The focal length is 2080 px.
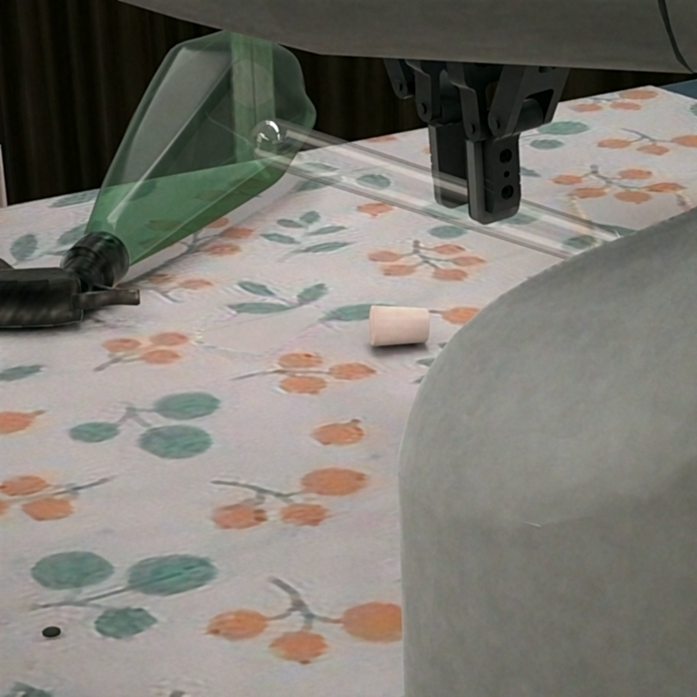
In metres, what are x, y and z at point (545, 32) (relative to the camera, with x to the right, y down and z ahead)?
(0.030, -0.049, 0.321)

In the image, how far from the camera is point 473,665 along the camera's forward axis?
1.151ft

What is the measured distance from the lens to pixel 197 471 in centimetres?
87.4

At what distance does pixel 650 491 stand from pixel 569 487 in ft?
0.045

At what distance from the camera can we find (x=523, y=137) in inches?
52.69

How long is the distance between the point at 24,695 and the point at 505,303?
38.5 centimetres

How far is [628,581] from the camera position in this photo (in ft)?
1.068

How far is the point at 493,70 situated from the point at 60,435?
249 millimetres

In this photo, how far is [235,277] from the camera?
1102 mm

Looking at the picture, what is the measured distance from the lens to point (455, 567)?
34.8cm

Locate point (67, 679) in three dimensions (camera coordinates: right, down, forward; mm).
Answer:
(-97, 114, 717)

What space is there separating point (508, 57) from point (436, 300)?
72.2 cm

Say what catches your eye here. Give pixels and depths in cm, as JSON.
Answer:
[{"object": "beige cork", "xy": [387, 324], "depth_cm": 98.6}, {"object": "glass tube", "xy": [367, 165], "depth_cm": 84.2}]

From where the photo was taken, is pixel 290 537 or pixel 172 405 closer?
pixel 290 537

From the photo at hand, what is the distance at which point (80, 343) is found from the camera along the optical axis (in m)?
1.019

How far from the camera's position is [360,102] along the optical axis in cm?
181.1

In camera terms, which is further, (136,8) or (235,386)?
(136,8)

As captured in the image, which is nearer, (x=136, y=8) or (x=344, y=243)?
(x=344, y=243)
